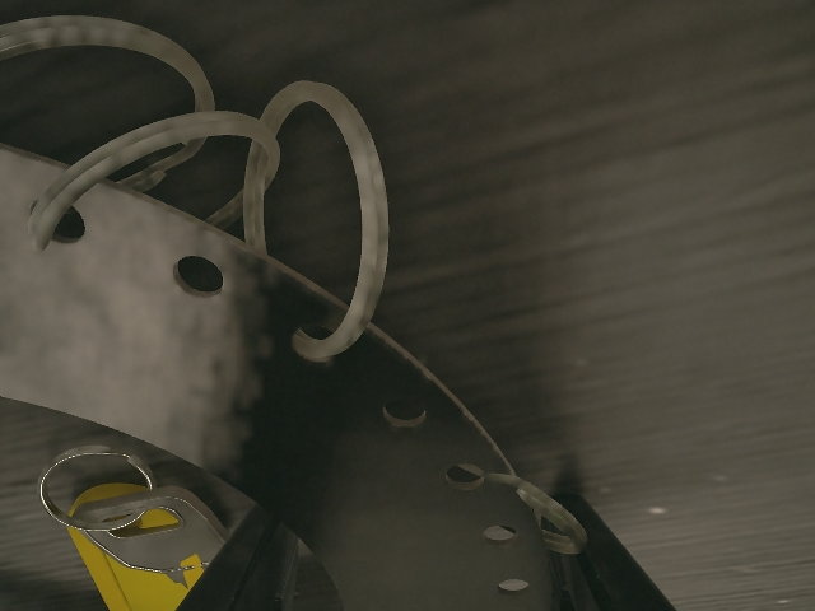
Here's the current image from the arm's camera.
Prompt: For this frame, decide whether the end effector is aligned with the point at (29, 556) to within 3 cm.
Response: no

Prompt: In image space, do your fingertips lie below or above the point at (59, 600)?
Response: above

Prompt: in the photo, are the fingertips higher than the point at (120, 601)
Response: yes

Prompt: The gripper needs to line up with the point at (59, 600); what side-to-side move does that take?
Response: 7.5 cm to the left

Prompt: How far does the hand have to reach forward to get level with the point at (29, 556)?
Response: 0.5 cm

